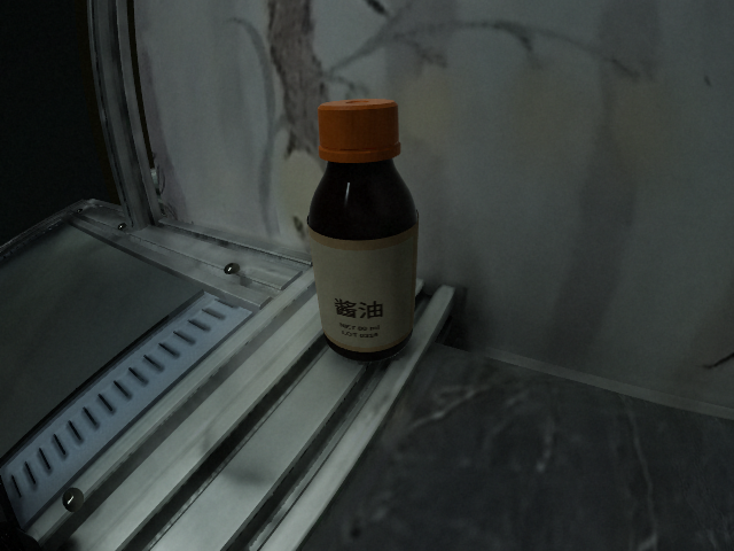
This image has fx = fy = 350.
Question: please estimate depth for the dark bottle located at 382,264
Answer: about 4.7 inches

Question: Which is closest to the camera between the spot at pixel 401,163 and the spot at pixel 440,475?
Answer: the spot at pixel 440,475

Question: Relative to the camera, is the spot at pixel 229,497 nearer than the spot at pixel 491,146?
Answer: yes

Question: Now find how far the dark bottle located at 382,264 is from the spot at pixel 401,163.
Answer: about 3.0 inches

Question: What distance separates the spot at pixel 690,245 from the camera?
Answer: about 4.5 inches

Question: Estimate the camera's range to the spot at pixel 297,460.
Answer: about 4.4 inches

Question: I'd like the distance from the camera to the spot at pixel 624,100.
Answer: about 4.1 inches

